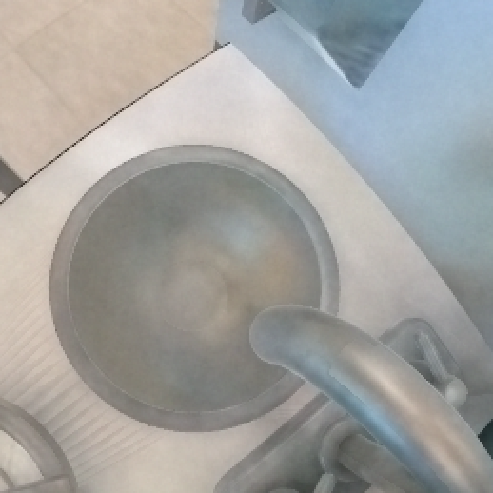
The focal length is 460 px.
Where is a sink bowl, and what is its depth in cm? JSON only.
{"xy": [183, 292], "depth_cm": 30.8}
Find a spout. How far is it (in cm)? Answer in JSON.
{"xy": [414, 421], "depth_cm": 8.7}
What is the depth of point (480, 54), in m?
0.125
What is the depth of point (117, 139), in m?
0.254
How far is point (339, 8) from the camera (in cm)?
14.7
